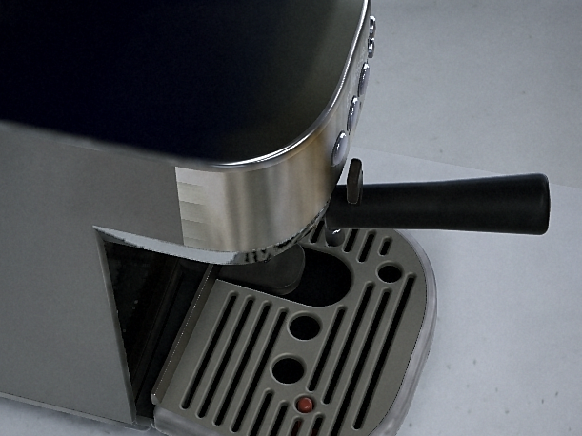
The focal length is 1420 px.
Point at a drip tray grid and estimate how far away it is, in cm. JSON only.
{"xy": [267, 382], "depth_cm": 83.8}
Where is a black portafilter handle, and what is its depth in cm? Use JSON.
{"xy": [507, 198], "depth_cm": 70.3}
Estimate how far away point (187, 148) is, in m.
0.615
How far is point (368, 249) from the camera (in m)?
0.914
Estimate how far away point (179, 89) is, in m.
0.628
